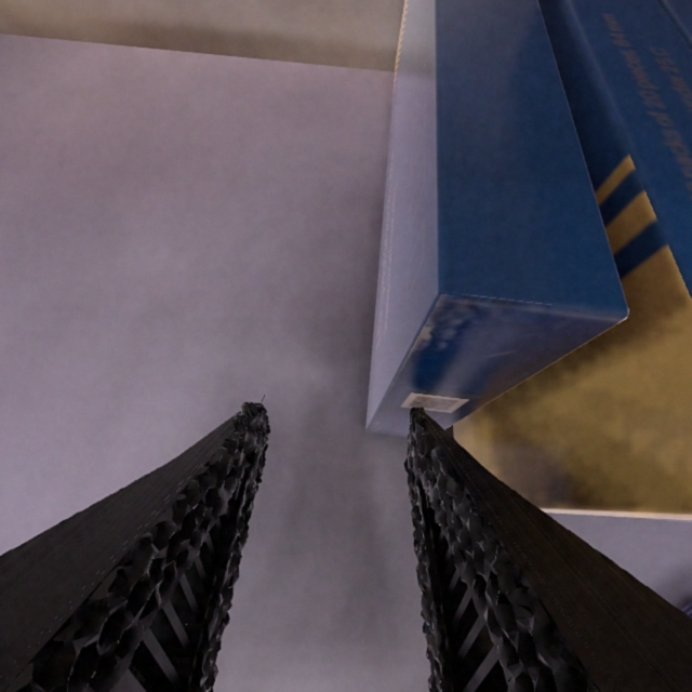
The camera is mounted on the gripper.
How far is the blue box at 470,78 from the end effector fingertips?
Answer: 8.8 centimeters
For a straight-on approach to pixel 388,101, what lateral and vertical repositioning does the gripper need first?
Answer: 2.7 centimeters right; 9.6 centimeters up
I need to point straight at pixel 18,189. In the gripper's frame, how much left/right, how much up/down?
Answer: 17.9 centimeters left; 5.0 centimeters up
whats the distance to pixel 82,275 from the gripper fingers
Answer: 15.0 centimeters
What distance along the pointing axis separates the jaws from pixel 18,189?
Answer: 12.2 centimeters
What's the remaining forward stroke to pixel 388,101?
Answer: 21.4 centimeters
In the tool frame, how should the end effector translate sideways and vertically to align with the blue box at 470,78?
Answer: 2.8 centimeters right; 8.3 centimeters up
